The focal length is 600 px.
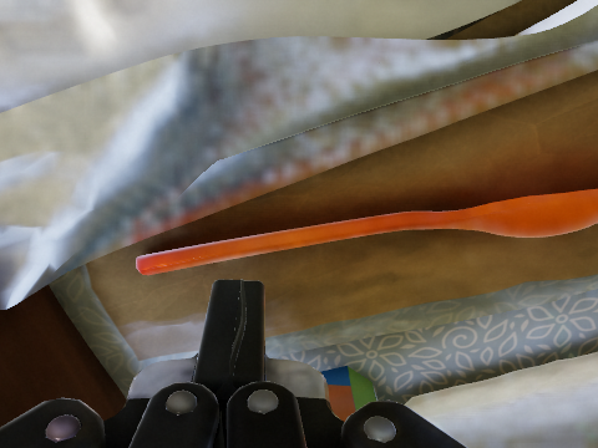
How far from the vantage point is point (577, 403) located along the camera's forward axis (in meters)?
0.219

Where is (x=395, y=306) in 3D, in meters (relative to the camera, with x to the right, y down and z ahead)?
(0.035, 0.030, 0.220)

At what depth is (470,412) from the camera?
22.6 centimetres

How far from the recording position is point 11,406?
6.75 inches

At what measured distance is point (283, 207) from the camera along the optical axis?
0.632 ft

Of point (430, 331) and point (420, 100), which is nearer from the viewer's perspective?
point (420, 100)

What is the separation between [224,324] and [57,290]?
0.111 metres

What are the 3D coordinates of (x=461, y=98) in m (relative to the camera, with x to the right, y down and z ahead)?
(0.042, -0.032, 0.158)

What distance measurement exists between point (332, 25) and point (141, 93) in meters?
0.061

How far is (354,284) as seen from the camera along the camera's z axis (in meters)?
0.210

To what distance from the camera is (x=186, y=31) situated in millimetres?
159

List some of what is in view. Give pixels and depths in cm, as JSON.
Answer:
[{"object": "orange spoon", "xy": [589, 204], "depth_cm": 17.2}]

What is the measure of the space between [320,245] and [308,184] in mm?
25

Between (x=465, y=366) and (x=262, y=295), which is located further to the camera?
(x=465, y=366)

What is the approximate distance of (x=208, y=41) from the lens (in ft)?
0.529

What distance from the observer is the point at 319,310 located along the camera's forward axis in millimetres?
216

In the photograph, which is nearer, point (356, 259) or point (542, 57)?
point (542, 57)

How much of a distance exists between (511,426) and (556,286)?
0.054 meters
